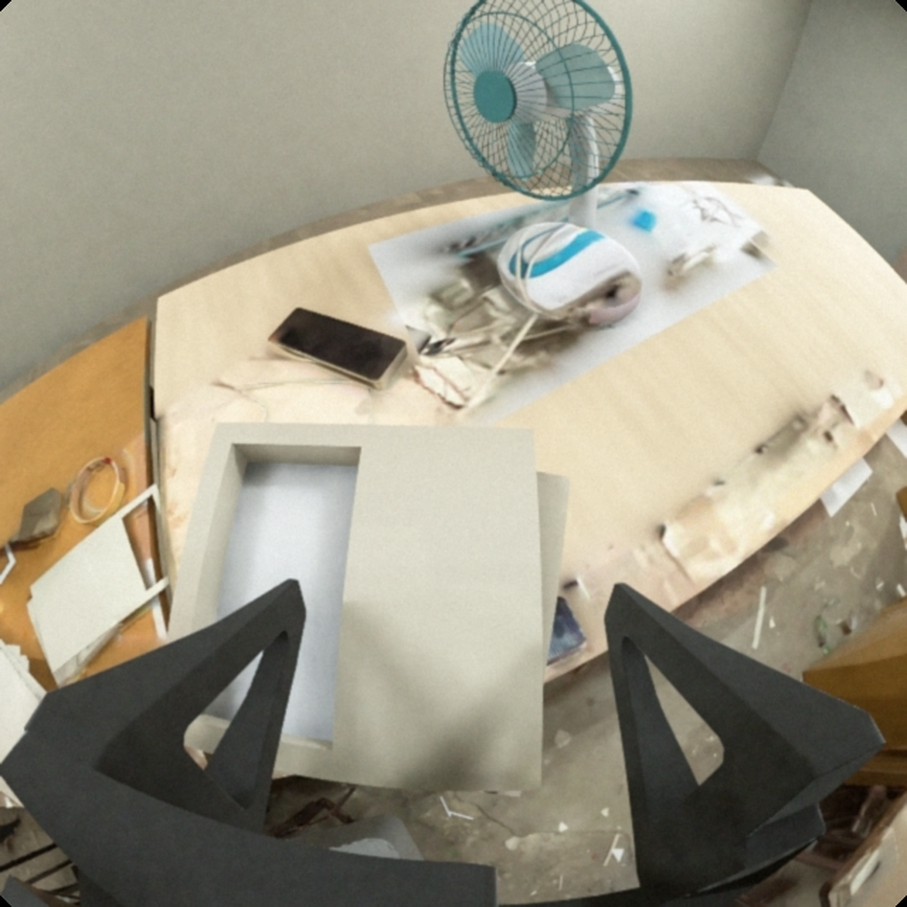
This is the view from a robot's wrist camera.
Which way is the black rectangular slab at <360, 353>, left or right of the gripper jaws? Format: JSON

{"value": "left"}

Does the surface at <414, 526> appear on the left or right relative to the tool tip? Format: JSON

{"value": "left"}

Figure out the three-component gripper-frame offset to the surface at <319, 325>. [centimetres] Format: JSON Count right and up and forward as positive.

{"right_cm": -16.7, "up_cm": 1.6, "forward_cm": 41.0}

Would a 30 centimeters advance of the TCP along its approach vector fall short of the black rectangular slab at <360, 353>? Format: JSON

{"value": true}

